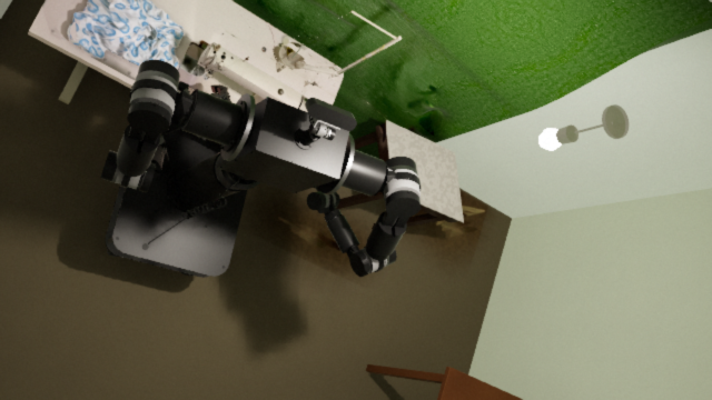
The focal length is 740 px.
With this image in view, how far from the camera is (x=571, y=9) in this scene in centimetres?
260.9

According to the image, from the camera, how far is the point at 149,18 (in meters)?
2.90

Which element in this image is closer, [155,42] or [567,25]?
[567,25]

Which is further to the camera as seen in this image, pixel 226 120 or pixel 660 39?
pixel 660 39

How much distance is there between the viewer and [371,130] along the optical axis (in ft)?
12.77

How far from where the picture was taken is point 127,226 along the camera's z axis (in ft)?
10.32

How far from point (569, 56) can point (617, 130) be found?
44.89 inches

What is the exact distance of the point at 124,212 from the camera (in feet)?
10.32

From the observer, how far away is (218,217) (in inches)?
131.99

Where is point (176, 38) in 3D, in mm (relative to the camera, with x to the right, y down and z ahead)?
(-727, -655, 2994)

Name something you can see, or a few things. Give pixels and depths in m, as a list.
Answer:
- thread stand (286, 55): 3.204 m

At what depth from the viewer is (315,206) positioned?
2.80 m

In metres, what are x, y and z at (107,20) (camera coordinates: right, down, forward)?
(-0.942, -0.681, 2.802)

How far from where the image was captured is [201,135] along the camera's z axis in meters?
2.25

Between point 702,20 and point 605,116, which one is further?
point 702,20

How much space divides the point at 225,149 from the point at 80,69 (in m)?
1.54

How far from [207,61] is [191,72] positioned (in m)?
0.19

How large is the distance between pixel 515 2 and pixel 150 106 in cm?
135.8
